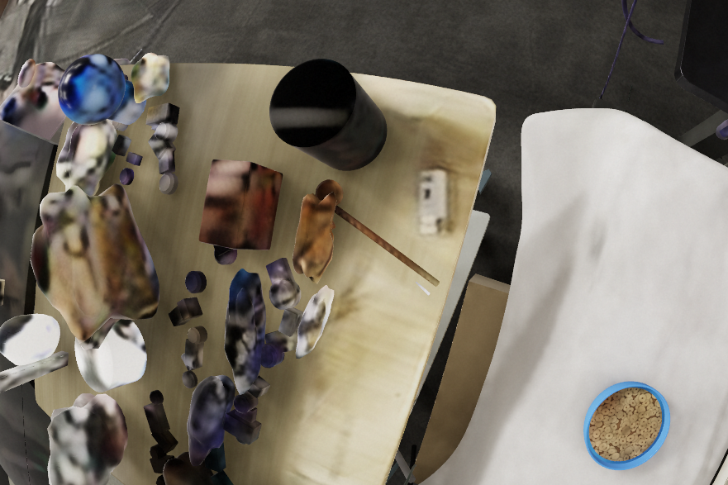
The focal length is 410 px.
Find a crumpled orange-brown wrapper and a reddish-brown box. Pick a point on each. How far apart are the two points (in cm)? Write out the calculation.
Crumpled orange-brown wrapper: pixel (306, 244), depth: about 37.3 cm
Reddish-brown box: pixel (251, 209), depth: about 36.6 cm
Offset in the image plane: about 6.2 cm
Depth offset = 37.3 - 36.6 = 0.7 cm
Total distance = sqrt(offset in the image plane^2 + depth offset^2) = sqrt(6.2^2 + 0.7^2) = 6.2 cm
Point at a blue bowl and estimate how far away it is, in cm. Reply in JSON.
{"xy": [617, 444], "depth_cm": 36.0}
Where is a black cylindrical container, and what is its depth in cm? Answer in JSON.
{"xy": [349, 137], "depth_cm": 30.9}
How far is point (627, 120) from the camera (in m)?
0.386
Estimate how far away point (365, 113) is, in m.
0.310
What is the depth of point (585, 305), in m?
0.396
